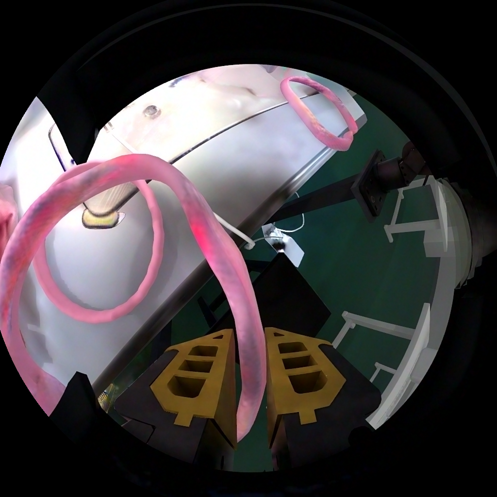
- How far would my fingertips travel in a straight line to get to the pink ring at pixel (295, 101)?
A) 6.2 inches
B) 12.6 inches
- B) 12.6 inches
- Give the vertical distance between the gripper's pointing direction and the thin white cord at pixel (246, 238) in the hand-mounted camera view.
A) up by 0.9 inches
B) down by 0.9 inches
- A) up by 0.9 inches
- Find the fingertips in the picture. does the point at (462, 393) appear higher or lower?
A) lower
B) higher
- A) lower
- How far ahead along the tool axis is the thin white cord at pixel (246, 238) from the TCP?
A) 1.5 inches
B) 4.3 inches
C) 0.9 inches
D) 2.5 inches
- B) 4.3 inches
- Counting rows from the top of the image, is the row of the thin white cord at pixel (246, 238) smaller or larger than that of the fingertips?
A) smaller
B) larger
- A) smaller
